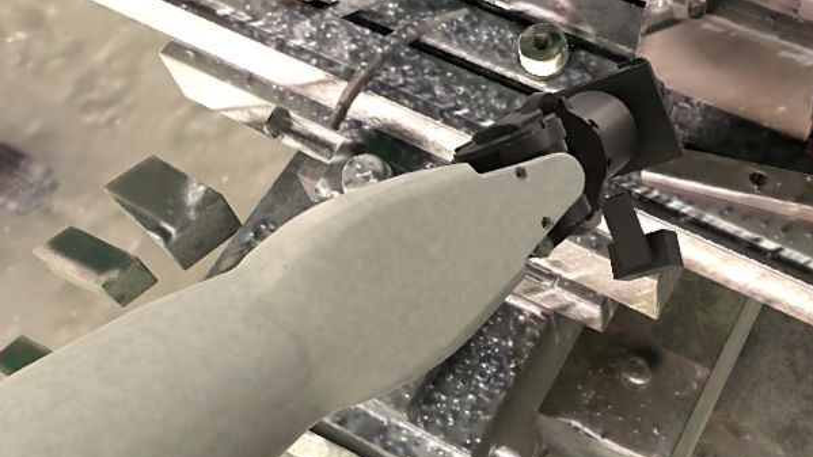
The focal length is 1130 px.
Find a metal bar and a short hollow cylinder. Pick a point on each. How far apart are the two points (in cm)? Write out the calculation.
Metal bar: at (772, 191), depth ~ 85.9 cm
Short hollow cylinder: at (540, 65), depth ~ 93.9 cm
Offset in the image plane ~ 20.0 cm
Depth offset = 93.9 - 85.9 = 8.0 cm
Total distance = sqrt(offset in the image plane**2 + depth offset**2) = sqrt(20.0**2 + 8.0**2) = 21.5 cm
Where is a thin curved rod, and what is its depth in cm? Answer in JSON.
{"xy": [358, 77], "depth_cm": 97.5}
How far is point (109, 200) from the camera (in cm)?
213.1
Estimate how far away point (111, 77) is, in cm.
228.7
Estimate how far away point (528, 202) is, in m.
0.591
